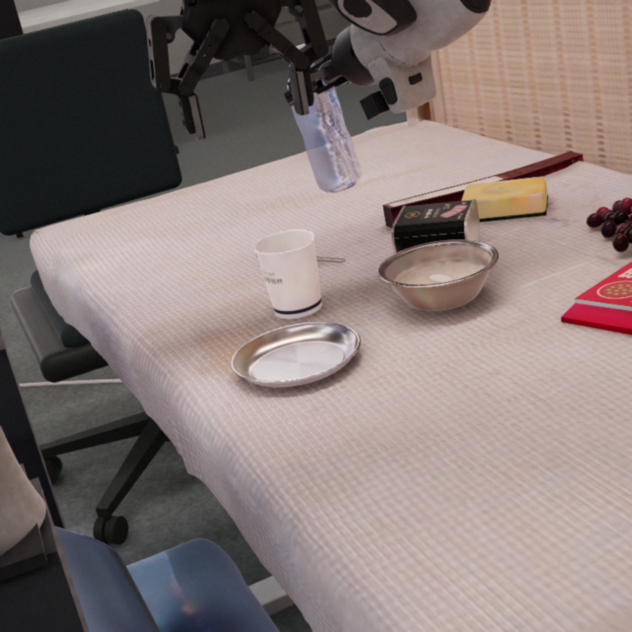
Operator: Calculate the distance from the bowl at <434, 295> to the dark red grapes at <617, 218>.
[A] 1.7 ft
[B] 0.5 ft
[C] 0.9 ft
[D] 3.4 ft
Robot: [C] 0.9 ft
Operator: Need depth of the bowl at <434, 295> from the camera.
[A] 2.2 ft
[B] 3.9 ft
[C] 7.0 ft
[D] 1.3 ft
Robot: [B] 3.9 ft
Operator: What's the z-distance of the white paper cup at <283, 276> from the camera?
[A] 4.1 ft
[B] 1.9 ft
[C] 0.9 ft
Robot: [A] 4.1 ft
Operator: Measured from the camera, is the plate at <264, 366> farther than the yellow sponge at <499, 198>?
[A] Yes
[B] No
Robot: [B] No
